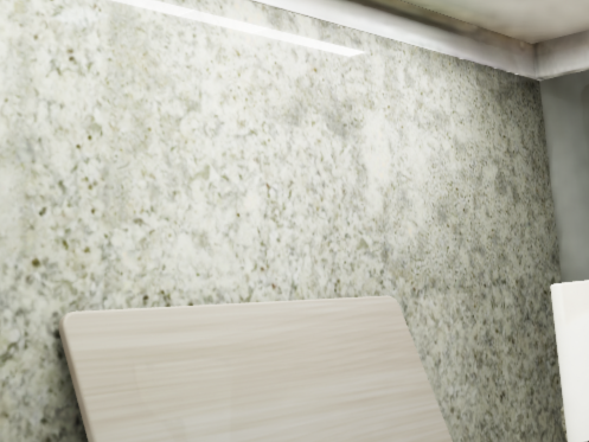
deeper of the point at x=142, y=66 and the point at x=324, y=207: The point at x=324, y=207
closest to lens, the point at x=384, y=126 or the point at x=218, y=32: The point at x=218, y=32
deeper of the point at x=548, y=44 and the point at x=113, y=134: The point at x=548, y=44
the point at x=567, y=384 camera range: 136.1 centimetres
